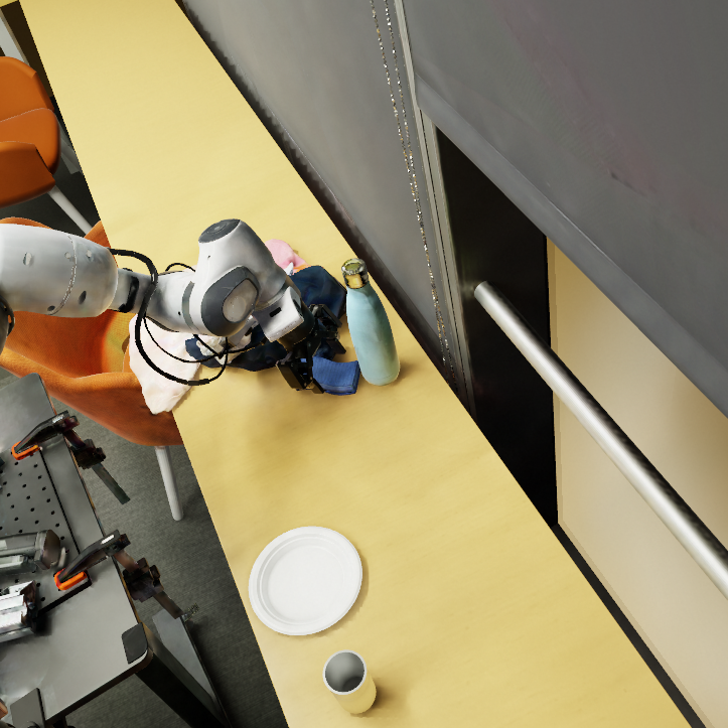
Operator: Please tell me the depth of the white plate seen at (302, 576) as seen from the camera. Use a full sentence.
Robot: Relative to the camera, the white plate seen at (302, 576) sits at a depth of 1.27 m.
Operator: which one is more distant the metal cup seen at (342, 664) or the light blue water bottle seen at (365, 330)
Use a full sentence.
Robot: Of the metal cup seen at (342, 664) and the light blue water bottle seen at (365, 330), the one with the larger depth is the light blue water bottle.
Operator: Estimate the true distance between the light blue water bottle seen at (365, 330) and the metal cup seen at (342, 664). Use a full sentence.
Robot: The real-world distance between the light blue water bottle seen at (365, 330) and the metal cup seen at (342, 664) is approximately 0.52 m.
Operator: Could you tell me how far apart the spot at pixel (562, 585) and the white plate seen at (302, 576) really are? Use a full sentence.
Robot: The real-world distance between the spot at pixel (562, 585) and the white plate seen at (302, 576) is approximately 0.38 m.
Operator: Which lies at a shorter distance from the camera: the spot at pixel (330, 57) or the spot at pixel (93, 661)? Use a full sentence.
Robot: Weighing the spot at pixel (330, 57) against the spot at pixel (93, 661) for camera distance, the nearer is the spot at pixel (93, 661).
